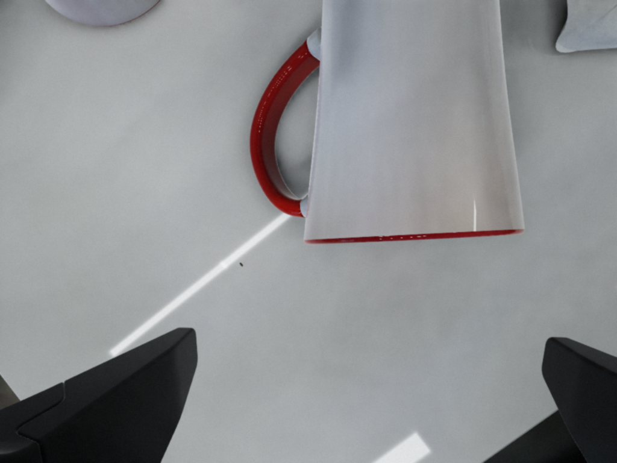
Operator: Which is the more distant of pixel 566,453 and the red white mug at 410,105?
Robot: Seen from the camera, of pixel 566,453 and the red white mug at 410,105 the further one is pixel 566,453.
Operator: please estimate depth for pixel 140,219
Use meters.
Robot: Pixel 140,219 has a depth from the camera of 0.237 m.
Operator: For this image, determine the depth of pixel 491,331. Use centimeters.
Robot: From where the picture was taken, pixel 491,331 is about 22.7 cm away.
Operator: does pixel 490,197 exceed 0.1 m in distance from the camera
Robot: Yes
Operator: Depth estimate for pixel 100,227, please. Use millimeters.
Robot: The distance from the camera to pixel 100,227 is 239 mm.
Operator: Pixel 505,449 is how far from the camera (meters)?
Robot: From the viewpoint of this photo, pixel 505,449 is 0.257 m away.
